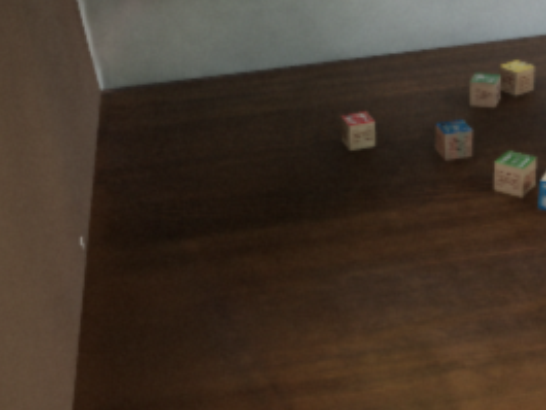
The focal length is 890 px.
**distance from camera to pixel [314, 143] in centimeters?**
96.9 cm.

**Tell me the distance from the camera to pixel [95, 209]. Measure in centimeters.**
87.5 cm.

**Is it pixel [192, 33] or pixel [382, 367] that's farther from the camera?**
Pixel [192, 33].

